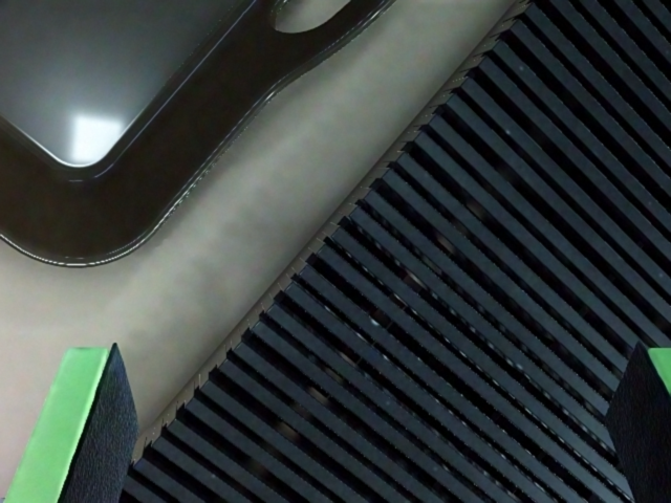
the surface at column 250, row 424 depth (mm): 215
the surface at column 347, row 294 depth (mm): 238
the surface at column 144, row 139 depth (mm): 216
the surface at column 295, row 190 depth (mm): 234
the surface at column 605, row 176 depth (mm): 234
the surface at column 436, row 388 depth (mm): 225
